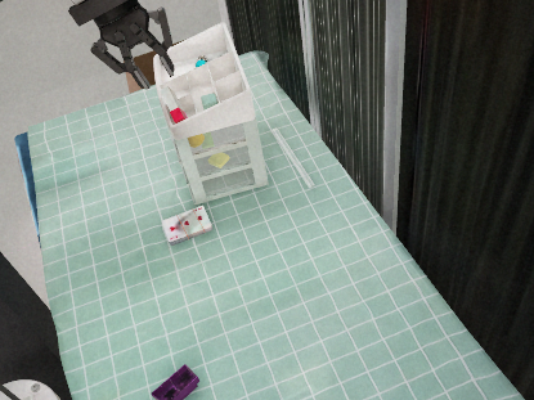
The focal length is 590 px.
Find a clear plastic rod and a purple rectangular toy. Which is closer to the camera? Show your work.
Clear plastic rod: pixel (297, 163), depth ≈ 119.3 cm
Purple rectangular toy: pixel (162, 394), depth ≈ 90.2 cm
Depths: 90.2 < 119.3
Answer: purple rectangular toy
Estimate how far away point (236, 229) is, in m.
1.113
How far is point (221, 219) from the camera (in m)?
1.131
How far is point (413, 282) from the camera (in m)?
1.004
